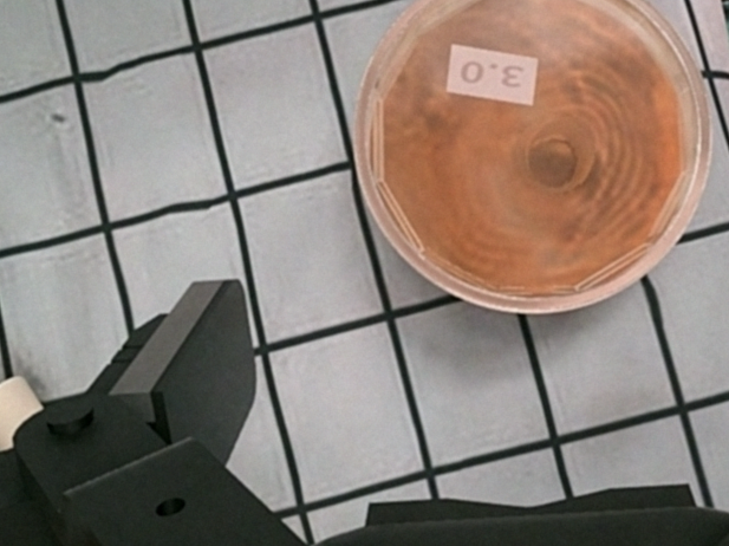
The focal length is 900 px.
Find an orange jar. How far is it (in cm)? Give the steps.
Location: (470, 169)
Endpoints: (416, 17), (649, 250)
Size in the image = sqrt((649 - 416)^2 + (250 - 17)^2) = 330 px
Real size: about 7.7 cm
Distance = focal length * real size / size in the image = 900 * 7.7 / 330 = 21.0 cm
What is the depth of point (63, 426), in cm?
9.8
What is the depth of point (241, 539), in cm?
7.2
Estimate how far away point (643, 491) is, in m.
0.086
